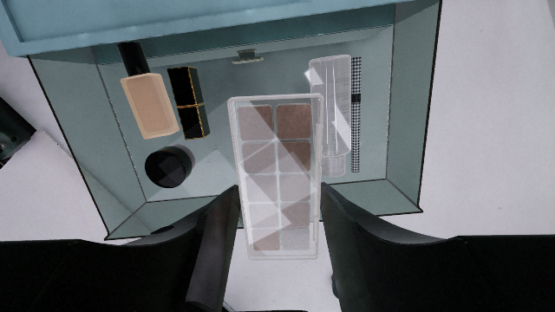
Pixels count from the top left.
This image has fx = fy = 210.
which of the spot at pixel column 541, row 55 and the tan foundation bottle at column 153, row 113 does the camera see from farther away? the spot at pixel column 541, row 55
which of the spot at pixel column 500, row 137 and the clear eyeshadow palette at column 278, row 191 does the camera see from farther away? the spot at pixel column 500, row 137
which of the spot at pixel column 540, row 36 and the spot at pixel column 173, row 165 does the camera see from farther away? the spot at pixel column 540, row 36
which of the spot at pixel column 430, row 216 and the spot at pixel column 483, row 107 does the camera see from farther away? the spot at pixel column 430, row 216
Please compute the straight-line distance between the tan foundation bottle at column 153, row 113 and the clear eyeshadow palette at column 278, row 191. 170 mm
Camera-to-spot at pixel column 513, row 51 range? 298 mm
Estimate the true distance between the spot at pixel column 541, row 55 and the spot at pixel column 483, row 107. 93 mm
